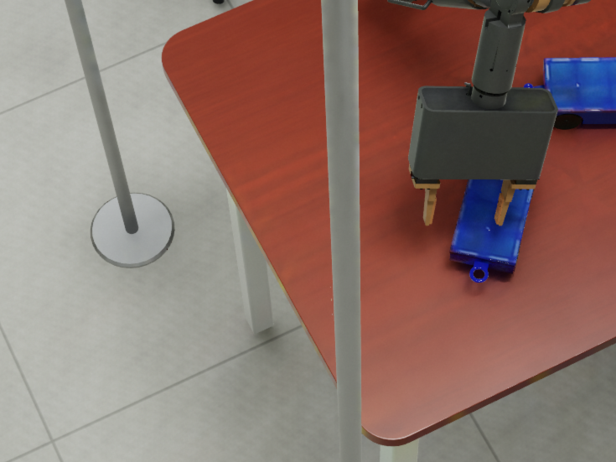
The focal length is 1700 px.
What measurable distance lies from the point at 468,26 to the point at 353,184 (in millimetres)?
929

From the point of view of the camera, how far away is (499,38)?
5.599 feet

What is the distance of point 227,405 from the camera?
2.661 m

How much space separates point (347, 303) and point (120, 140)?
1.584 m

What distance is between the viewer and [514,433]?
2624 millimetres

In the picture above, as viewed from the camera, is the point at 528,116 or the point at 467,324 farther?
the point at 467,324

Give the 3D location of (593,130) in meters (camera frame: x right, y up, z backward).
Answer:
(0.337, 0.119, -2.014)

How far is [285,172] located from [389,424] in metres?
0.339

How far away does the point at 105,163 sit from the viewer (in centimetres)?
287.6

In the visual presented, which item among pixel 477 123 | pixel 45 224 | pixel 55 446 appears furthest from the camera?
pixel 45 224

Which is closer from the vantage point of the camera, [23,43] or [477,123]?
[477,123]

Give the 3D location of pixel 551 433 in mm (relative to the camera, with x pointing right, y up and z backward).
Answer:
(375, -312, -2622)

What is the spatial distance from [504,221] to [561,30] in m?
0.304

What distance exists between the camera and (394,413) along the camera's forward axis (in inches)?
72.92

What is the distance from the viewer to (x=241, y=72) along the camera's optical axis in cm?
206.9

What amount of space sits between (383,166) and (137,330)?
0.846 metres

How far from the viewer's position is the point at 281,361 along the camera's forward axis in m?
2.693

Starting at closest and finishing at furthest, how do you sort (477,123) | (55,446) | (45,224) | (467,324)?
(477,123), (467,324), (55,446), (45,224)

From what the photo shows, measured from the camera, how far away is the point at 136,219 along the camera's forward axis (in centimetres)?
277.3

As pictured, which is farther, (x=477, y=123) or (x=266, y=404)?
(x=266, y=404)

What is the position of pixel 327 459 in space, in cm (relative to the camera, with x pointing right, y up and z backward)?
(3.0, -35.2, -261.3)

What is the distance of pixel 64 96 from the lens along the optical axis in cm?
294.3

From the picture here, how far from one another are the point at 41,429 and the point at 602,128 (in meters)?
1.083
